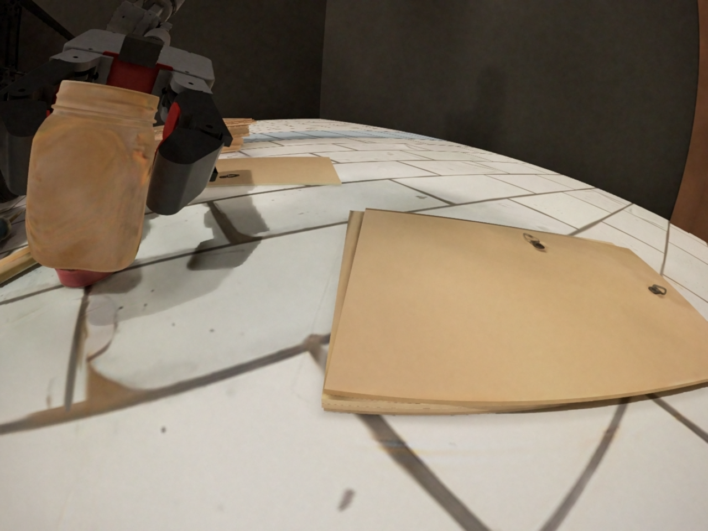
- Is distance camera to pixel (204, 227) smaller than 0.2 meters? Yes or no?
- No.
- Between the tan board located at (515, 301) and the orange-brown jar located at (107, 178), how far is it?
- 0.228 meters.
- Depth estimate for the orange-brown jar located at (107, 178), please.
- 0.110 meters.
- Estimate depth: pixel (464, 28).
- 0.980 meters.
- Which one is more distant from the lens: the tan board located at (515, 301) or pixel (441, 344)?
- The tan board located at (515, 301).
